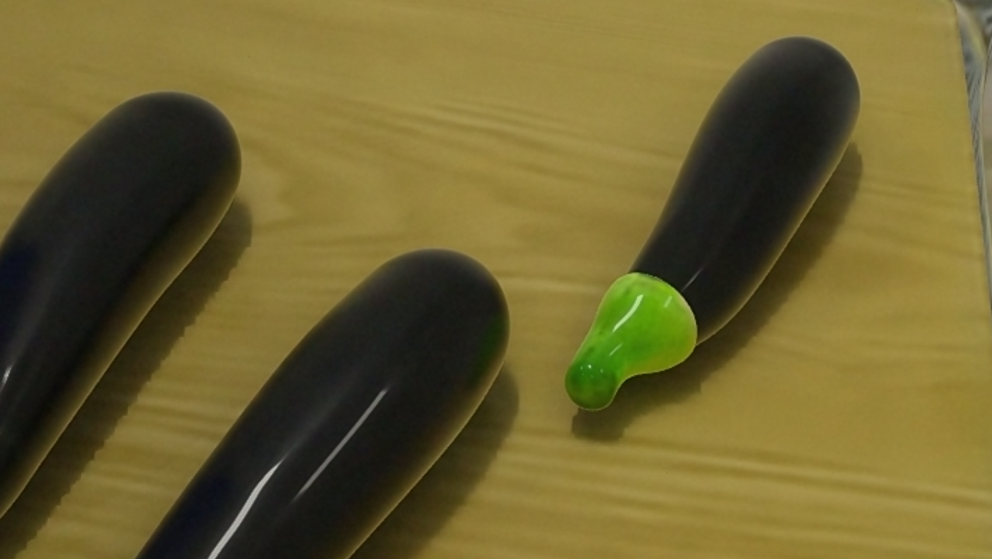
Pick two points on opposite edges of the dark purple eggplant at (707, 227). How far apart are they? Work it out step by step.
Physical size ~ 3.4 cm
Edge pixels: (665, 202), (772, 266)
Apparent size = sqrt((772 - 665)**2 + (266 - 202)**2) = 125 px
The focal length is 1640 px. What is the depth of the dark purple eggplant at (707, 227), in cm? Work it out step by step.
Depth = focal length * physical size / apparent size = 1640 * 3.4 / 125 = 44.6 cm
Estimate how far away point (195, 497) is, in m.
0.334
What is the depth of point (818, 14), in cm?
59.3
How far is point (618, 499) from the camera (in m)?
0.388
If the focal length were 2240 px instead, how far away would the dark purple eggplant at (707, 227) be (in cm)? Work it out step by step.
Depth = focal length * physical size / apparent size = 2240 * 3.4 / 125 = 60.9 cm
